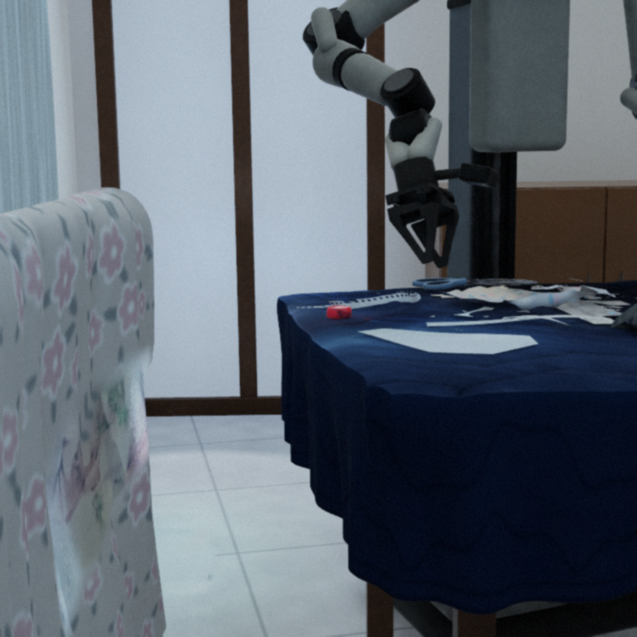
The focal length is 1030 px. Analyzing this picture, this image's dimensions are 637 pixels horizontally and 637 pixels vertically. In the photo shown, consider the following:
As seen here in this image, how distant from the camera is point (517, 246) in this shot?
3.12 m

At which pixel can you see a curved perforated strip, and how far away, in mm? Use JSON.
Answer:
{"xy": [414, 299], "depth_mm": 1610}

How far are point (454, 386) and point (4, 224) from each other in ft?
1.60

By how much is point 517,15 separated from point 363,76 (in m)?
0.44

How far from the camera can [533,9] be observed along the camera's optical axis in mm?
1828

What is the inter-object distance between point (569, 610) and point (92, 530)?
97.4cm

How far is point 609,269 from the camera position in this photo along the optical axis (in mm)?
3130

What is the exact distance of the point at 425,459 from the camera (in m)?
1.08

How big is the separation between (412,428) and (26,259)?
427 millimetres

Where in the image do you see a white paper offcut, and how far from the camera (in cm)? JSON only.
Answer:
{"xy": [444, 340], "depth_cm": 130.3}

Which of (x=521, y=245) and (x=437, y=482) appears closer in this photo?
(x=437, y=482)

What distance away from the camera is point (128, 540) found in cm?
145.8

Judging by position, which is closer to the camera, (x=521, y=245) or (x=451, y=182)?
(x=451, y=182)

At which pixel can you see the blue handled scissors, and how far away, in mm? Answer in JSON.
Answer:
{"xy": [443, 284], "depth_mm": 1726}

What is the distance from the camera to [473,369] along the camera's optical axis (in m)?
1.15

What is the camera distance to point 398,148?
142.9cm

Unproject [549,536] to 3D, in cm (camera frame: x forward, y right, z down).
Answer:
(110.6, 24.9, 23.5)

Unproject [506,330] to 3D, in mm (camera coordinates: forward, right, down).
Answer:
(1374, 252, 16)

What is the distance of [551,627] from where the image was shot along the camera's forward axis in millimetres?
1847

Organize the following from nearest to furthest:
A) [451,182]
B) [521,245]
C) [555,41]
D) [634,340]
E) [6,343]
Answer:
[6,343] < [634,340] < [555,41] < [451,182] < [521,245]
